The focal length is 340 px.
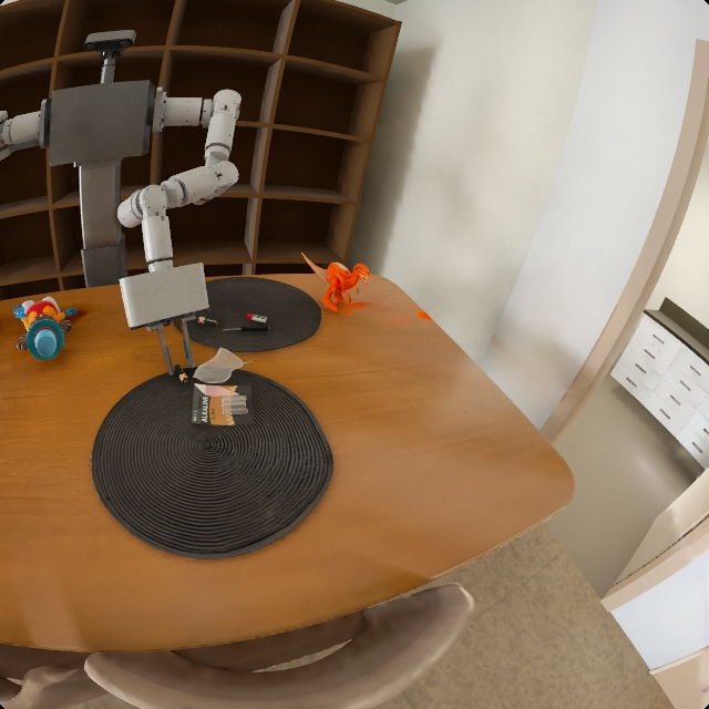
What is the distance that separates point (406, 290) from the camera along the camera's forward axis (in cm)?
226.7

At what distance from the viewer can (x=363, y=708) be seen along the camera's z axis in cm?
21.8

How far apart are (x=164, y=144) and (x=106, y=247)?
3.893ft

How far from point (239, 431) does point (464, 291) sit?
5.065 feet

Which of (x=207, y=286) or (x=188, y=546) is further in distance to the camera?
(x=207, y=286)

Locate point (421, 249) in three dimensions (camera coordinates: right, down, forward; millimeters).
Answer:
(422, -660, 2069)

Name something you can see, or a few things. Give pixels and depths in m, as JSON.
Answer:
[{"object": "clear plastic bag", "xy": [205, 373], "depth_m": 0.610}, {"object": "black round placemat", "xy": [229, 507], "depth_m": 0.419}, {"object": "battery blister pack", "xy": [235, 407], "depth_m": 0.566}, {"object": "orange toy dinosaur", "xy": [338, 275], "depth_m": 0.886}]

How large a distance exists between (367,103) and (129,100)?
5.036 feet

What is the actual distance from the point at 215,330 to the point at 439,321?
1.503 meters

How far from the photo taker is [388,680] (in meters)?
0.251

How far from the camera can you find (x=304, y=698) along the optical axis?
0.245 metres

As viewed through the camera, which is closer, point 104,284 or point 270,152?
point 104,284

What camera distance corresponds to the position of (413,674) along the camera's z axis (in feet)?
0.834

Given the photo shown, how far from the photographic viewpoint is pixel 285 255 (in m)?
2.069

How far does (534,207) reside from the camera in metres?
1.296

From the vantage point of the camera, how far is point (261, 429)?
21.62 inches

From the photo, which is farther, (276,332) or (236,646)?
(276,332)

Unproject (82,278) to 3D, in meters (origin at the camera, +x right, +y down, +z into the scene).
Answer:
(-1.822, -0.508, 1.758)
